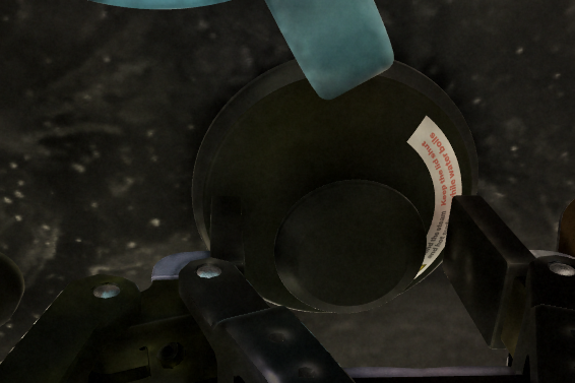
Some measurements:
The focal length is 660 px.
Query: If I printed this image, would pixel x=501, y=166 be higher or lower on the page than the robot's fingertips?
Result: Higher
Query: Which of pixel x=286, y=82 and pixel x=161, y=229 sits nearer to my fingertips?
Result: Pixel x=286, y=82
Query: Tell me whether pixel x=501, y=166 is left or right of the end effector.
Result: Right
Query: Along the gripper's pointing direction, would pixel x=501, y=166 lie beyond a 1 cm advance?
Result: Yes
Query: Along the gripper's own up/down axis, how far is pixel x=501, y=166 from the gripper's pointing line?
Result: Up by 0.5 cm
